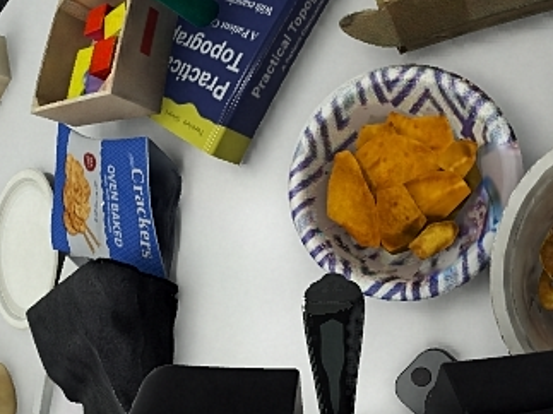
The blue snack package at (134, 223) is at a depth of 38.7 centimeters.
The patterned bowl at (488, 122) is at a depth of 23.8 centimeters.
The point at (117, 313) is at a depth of 33.5 centimeters.
